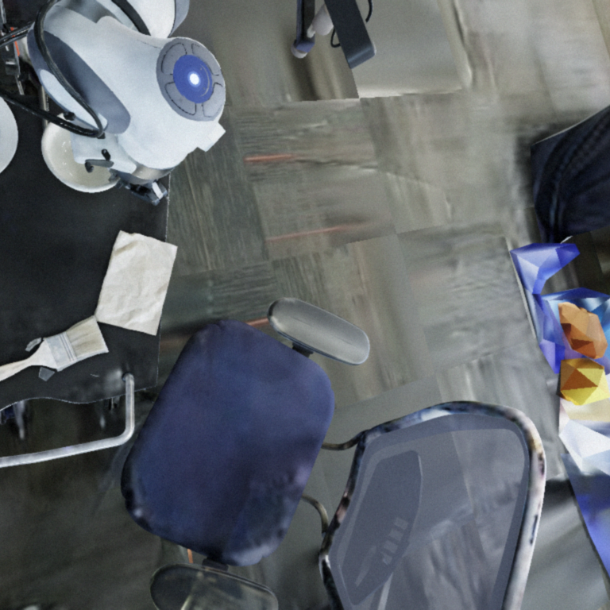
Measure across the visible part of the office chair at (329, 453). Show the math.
Actual span ≈ 79.8 cm
Opposite edges: (128, 453), (544, 453)
Span in the image = 544 - 128 = 416 px
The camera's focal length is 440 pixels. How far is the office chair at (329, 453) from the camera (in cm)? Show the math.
Depth = focal length * actual span / span in the image = 440 * 79.8 / 416 = 84.4 cm
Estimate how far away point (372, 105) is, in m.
1.935
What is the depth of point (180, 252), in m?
1.553
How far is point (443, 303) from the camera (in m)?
1.918
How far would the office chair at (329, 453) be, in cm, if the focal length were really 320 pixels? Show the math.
Depth = focal length * actual span / span in the image = 320 * 79.8 / 416 = 61.4 cm
